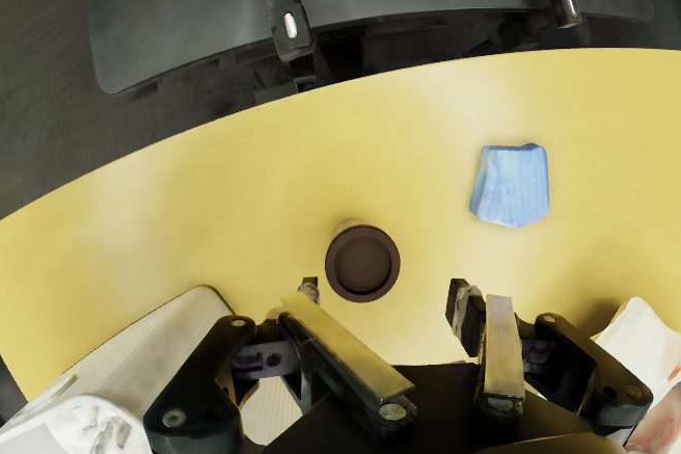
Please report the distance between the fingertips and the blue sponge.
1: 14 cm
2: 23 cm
1: 14 cm
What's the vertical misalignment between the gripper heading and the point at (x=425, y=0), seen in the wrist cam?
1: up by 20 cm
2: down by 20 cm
1: up by 20 cm
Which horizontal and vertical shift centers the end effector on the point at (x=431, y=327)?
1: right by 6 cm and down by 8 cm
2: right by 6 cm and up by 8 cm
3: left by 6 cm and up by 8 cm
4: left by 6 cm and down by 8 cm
1: right by 6 cm and down by 8 cm
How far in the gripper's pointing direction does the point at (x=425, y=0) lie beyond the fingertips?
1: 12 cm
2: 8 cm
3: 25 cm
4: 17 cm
1: 12 cm
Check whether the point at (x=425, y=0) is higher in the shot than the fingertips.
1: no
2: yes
2: yes
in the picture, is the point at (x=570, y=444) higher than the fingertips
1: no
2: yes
1: no
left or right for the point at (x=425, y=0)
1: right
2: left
1: right
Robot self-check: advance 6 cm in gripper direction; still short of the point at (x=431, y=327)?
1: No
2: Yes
2: Yes
